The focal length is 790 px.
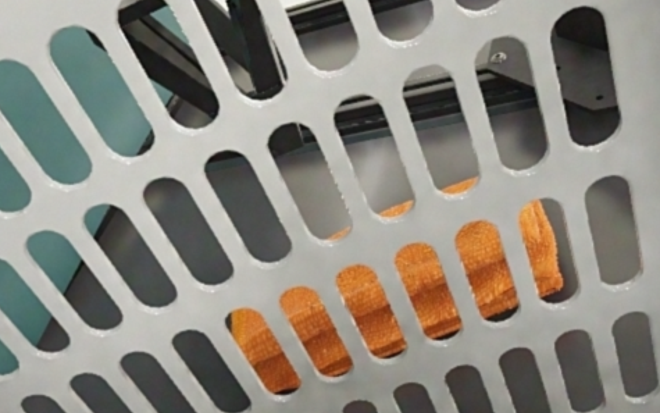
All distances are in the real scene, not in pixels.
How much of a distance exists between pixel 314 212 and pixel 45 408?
193 mm

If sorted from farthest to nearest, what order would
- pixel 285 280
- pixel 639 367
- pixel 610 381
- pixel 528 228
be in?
pixel 528 228 > pixel 639 367 > pixel 610 381 > pixel 285 280

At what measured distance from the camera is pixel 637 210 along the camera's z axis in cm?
18.9

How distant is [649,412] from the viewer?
0.23m

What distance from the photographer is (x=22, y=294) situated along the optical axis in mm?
489

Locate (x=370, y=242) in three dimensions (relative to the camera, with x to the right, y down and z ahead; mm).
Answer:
(10, 9, 193)

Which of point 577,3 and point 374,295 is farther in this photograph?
point 374,295

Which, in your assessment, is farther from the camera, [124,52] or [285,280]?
[285,280]

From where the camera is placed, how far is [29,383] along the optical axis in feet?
0.69

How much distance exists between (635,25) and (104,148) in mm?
117

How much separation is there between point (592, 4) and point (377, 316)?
0.749ft

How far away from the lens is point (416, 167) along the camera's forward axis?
18.3cm

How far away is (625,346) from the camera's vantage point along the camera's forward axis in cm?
32.3

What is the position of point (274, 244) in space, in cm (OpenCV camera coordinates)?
(-3.3, 2.2, 47.2)

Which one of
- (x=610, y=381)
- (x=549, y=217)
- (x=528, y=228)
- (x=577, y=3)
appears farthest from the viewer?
(x=549, y=217)

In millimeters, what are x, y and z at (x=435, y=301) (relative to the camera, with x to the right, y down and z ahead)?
(48, 43, 360)

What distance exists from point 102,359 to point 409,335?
8.2 cm

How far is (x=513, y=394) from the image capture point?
32.8cm

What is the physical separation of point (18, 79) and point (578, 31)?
36.1 cm

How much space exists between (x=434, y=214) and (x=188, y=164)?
0.06 metres

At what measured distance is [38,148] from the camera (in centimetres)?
53.3

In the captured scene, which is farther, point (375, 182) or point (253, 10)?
point (375, 182)

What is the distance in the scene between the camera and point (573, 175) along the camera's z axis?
0.18 metres
